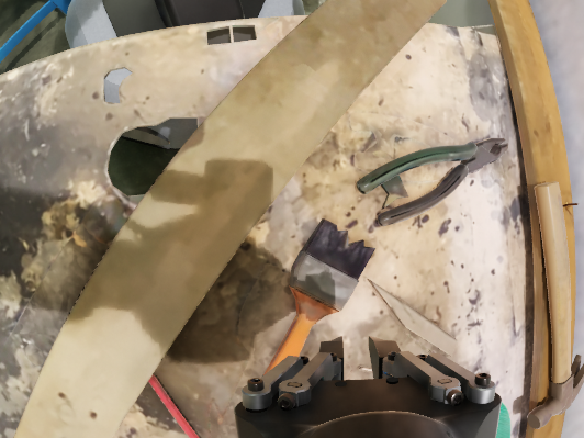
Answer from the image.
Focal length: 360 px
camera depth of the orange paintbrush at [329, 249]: 31.6 cm
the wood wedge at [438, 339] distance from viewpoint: 35.0 cm
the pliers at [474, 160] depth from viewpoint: 34.6 cm
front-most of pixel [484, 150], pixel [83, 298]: Pixel [83, 298]
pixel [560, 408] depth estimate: 32.8 cm
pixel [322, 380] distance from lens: 13.5 cm
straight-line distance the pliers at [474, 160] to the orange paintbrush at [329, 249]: 18.5 cm
